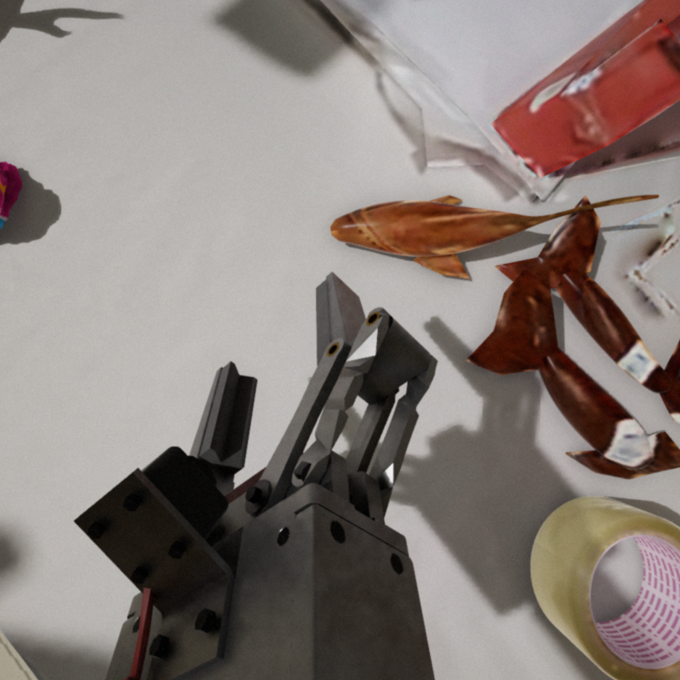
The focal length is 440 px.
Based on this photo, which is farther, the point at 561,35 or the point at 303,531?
the point at 561,35

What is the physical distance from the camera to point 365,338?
0.142 meters

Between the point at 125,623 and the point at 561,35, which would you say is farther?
the point at 561,35

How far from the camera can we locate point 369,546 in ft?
0.366

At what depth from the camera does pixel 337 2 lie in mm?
347

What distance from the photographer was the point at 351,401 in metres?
0.132

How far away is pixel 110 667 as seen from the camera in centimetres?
12.4

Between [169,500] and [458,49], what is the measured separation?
15.20 inches

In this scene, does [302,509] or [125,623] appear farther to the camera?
[125,623]

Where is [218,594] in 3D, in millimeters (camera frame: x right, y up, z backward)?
(-29, -61, -106)

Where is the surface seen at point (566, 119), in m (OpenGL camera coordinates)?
(0.170, 0.165, -0.322)

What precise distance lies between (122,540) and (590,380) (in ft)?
1.008

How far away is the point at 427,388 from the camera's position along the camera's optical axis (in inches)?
6.04

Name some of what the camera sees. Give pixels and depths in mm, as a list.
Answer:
- small brown wooden shark (386, 222): 302 mm
- red tape dispenser (612, 69): 297 mm

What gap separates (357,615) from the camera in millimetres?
94

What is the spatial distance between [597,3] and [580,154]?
15.0 centimetres

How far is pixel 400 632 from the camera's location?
10.1 centimetres

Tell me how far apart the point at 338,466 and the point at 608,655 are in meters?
0.274
